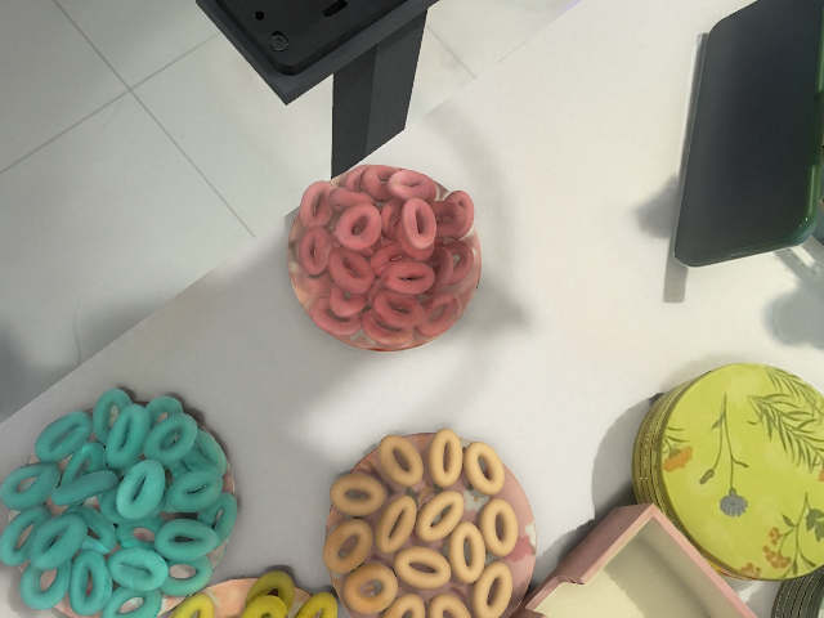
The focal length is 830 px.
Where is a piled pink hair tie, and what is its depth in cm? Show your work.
Location: (313, 237)
Endpoints: (308, 272), (322, 226)
Apparent size = √((322 - 308)² + (272 - 226)²) = 48 px
Physical size ≈ 2.4 cm
Distance = focal length × physical size / apparent size = 830 × 2.4 / 48 = 41.5 cm
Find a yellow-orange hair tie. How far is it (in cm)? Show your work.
Location: (444, 572)
Endpoints: (393, 567), (450, 567)
Apparent size = 450 - 393 = 57 px
Physical size ≈ 2.6 cm
Distance = focal length × physical size / apparent size = 830 × 2.6 / 57 = 37.9 cm
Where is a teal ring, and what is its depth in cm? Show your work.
Location: (74, 434)
Endpoints: (52, 421), (75, 451)
Apparent size = √((75 - 52)² + (451 - 421)²) = 38 px
Physical size ≈ 1.7 cm
Distance = focal length × physical size / apparent size = 830 × 1.7 / 38 = 37.1 cm
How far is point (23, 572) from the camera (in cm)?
36.4
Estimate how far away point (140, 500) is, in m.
0.363
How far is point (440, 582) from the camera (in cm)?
38.1
